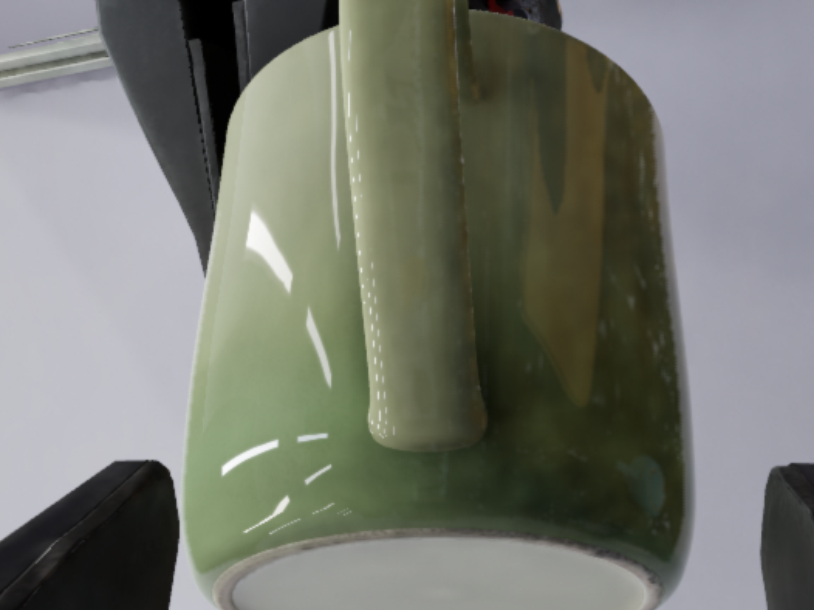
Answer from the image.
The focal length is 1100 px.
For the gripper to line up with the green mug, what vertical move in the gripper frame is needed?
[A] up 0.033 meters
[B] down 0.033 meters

[A] up 0.033 meters

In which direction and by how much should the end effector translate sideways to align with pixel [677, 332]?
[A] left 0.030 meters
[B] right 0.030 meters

[B] right 0.030 meters

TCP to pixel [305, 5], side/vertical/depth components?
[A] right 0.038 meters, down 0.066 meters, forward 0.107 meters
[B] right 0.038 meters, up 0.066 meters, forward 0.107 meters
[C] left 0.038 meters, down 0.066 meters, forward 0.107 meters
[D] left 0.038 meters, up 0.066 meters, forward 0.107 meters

[D] left 0.038 meters, up 0.066 meters, forward 0.107 meters

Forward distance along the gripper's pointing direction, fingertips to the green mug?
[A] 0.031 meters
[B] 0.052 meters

[B] 0.052 meters

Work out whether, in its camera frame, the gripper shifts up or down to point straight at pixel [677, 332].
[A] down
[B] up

[B] up

